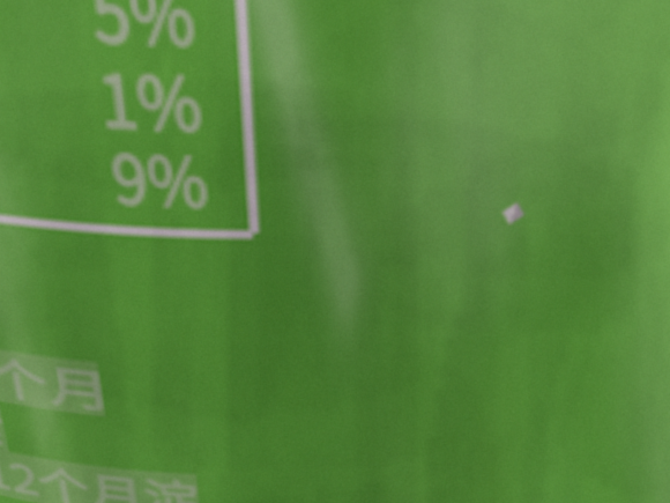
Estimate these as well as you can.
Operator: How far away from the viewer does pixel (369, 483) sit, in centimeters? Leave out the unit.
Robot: 3.8
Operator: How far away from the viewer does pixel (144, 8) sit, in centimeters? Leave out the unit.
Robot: 2.9
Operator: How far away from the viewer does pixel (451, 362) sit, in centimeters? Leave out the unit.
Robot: 3.6
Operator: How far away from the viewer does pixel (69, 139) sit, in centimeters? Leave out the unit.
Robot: 3.2
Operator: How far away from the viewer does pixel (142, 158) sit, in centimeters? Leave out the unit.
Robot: 3.2
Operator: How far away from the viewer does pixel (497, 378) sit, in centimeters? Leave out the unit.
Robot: 3.6
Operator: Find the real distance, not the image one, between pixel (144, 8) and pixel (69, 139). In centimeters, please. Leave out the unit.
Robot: 0.5
